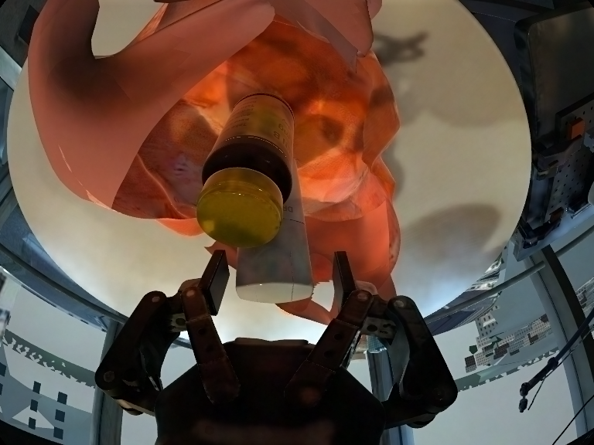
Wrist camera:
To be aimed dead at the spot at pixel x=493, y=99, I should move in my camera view up.
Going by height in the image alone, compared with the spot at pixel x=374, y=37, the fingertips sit lower.
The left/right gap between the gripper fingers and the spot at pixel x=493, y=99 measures 7.5 inches right.
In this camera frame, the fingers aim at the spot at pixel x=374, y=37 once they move up.
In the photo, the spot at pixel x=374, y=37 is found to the right of the gripper.
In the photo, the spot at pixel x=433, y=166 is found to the right of the gripper.
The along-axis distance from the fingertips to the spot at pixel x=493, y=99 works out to 2.4 inches.
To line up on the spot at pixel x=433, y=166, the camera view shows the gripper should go up.
